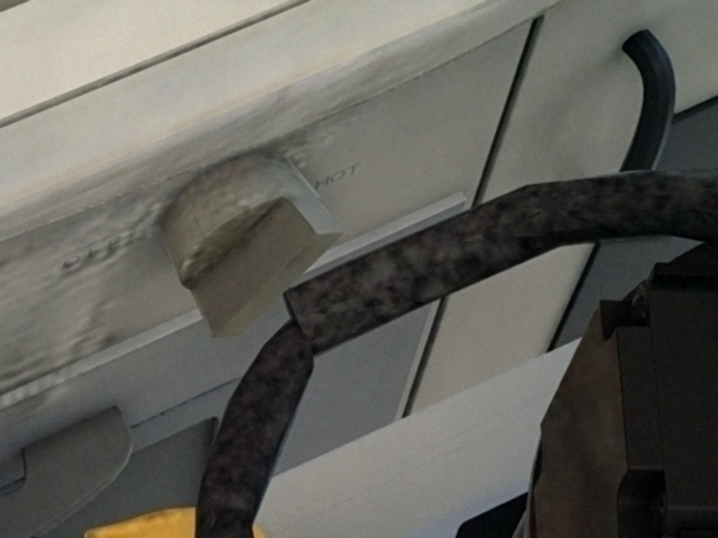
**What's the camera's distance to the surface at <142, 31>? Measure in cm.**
It's 49.3cm away.

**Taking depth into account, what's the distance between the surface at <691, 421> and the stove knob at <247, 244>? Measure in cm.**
31.3cm or so.

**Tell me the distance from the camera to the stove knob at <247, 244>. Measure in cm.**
Roughly 53.2cm from the viewpoint.

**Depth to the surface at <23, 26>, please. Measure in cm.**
Maybe 49.0cm.

